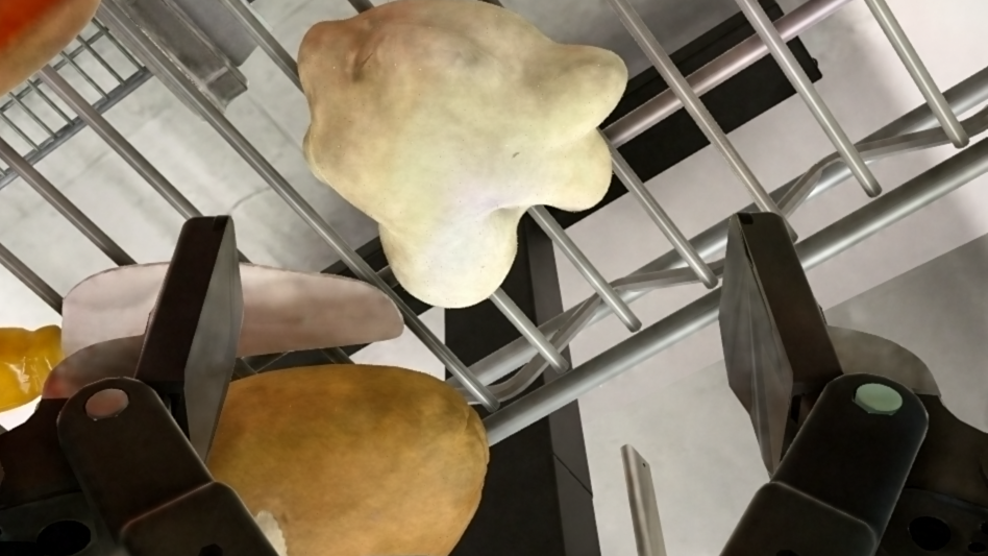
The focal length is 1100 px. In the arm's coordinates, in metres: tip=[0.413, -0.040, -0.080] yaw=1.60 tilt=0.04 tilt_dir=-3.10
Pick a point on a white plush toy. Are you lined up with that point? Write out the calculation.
White plush toy: at (488, 136)
Going straight down, the gripper lands at: (480, 188)
Error right in the image ≈ 0.001 m
Error up in the image ≈ 0.011 m
Image right, in the arm's axes = (cos(yaw), sin(yaw)) = (cos(1.60), sin(1.60)) = (-0.029, 1.000)
Image up, in the arm's axes = (-sin(yaw), cos(yaw)) = (-1.000, -0.029)
Move = error right × image right + error up × image up = 0.001 × (-0.029, 1.000) + 0.011 × (-1.000, -0.029) = (-0.011, 0.001) m
Goal = tip + move = (0.413, -0.040) + (-0.011, 0.001) = (0.402, -0.039) m
Length of the move = √((-0.011)² + 0.001²) = 0.011 m
Lined up (within 0.02 m)? 0.011 < 0.02, so yes
